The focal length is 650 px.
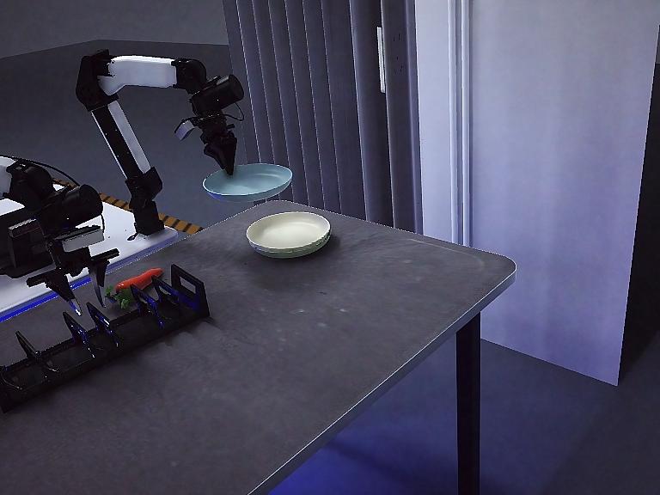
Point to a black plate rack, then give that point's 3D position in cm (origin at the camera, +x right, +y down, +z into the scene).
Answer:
[102,345], at (-42.2, 18.3, 121.1)

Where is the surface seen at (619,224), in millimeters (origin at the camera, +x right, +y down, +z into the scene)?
(844, -67, 1906)

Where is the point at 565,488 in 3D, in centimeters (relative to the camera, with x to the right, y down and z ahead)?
(63.5, 65.1, 176.4)

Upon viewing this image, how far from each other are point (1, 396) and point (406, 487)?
115.0 centimetres

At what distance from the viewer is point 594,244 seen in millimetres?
1983

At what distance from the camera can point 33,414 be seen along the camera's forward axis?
3.468ft

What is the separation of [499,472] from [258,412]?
108.5 cm

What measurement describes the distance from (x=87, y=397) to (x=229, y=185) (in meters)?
0.58

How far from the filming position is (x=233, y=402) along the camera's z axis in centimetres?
103.6

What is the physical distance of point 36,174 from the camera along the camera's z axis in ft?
3.77

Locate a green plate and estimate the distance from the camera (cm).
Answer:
[296,253], 146.0 cm

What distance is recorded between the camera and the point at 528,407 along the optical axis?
6.780 feet

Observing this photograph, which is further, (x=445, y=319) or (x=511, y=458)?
(x=511, y=458)

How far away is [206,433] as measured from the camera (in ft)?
3.20

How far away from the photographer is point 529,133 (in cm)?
198.6

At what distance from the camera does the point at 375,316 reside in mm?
1227

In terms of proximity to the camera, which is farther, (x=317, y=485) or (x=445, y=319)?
(x=317, y=485)

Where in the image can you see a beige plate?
[282, 226]

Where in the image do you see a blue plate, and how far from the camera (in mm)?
[275, 180], 1486 mm

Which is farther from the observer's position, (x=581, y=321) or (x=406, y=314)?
(x=581, y=321)

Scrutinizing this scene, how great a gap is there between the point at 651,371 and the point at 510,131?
3.064ft
